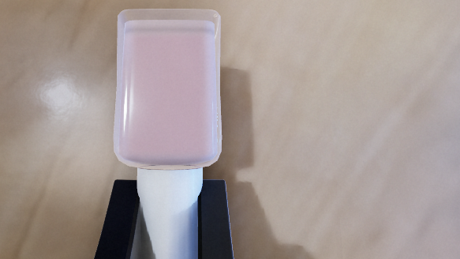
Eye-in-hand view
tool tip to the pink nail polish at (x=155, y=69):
4.3 cm
